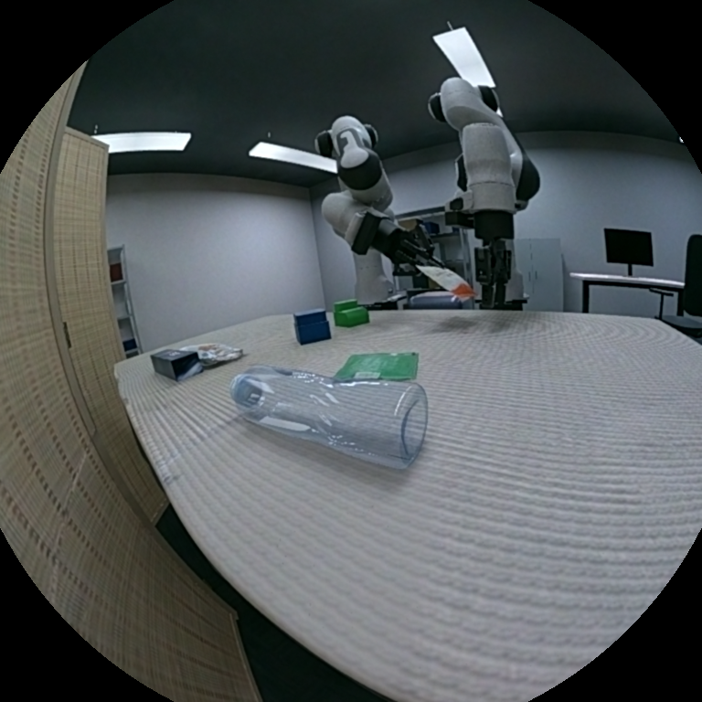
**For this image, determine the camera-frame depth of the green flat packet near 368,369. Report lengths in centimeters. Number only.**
32.5

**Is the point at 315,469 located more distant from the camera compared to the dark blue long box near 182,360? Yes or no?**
no

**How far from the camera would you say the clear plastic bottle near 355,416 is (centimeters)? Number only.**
14.8

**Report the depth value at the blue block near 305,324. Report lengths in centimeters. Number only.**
51.4

